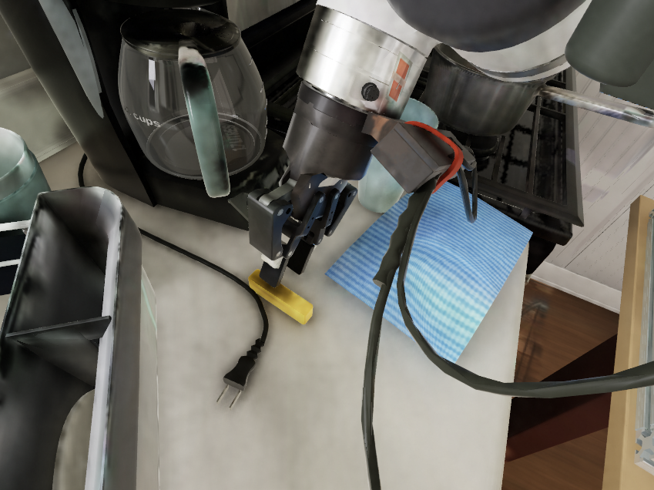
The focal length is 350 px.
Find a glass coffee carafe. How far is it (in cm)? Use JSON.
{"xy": [175, 58], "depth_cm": 30.8}
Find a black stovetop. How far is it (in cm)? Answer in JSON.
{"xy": [569, 207], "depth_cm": 47.4}
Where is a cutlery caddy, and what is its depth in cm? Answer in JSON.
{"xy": [79, 236], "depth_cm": 26.1}
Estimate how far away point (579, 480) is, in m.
1.122
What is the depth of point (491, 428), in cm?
31.6
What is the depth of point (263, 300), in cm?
36.6
